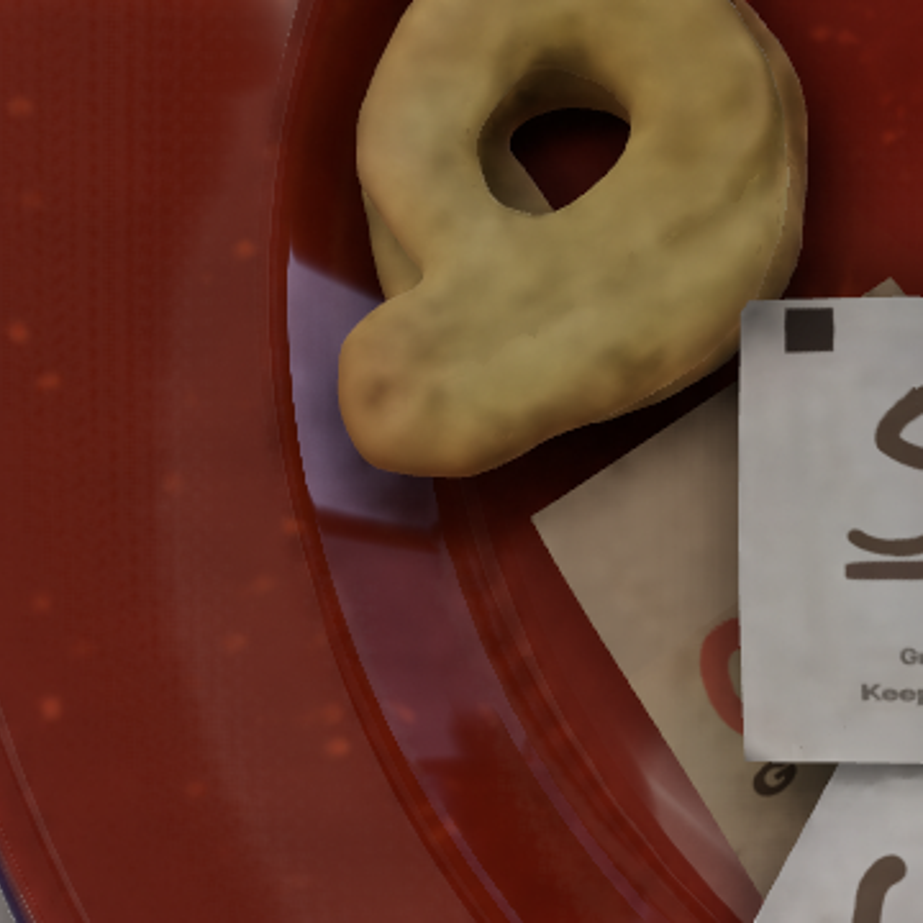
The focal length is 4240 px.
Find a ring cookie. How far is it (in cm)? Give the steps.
Position in the image: (639, 273)
Opposite edges: (369, 238), (802, 238)
Span in the image = 802 − 369 = 433 px
Real span ≈ 3.8 cm
Depth = focal length × real span / span in the image = 4240 × 3.8 / 433 = 37.2 cm
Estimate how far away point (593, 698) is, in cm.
37.1
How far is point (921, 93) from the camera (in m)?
0.382
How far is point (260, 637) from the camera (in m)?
0.362
